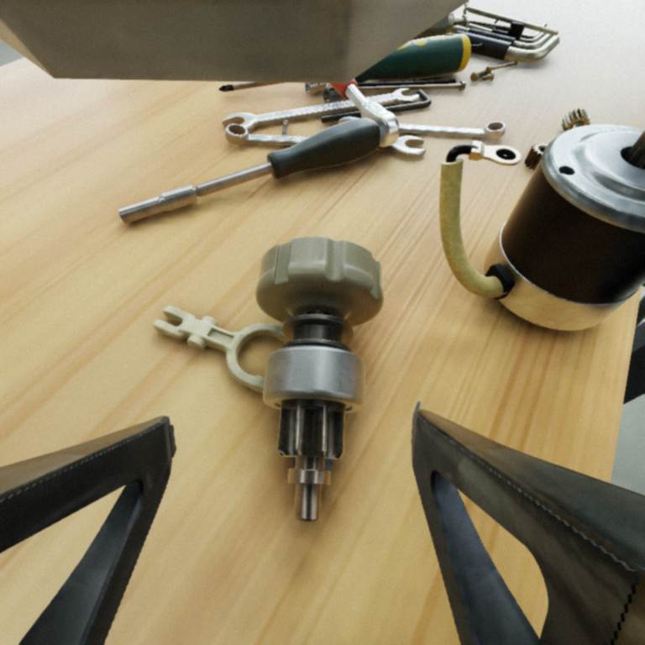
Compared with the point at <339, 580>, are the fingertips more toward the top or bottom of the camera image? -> top
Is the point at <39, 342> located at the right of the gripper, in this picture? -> no
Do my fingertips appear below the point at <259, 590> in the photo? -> no
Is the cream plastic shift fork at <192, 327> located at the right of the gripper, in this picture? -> no
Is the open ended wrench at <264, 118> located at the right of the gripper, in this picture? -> no
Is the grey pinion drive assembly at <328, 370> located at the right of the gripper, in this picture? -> yes
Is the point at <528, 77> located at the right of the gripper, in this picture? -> yes
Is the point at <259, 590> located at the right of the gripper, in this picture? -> no
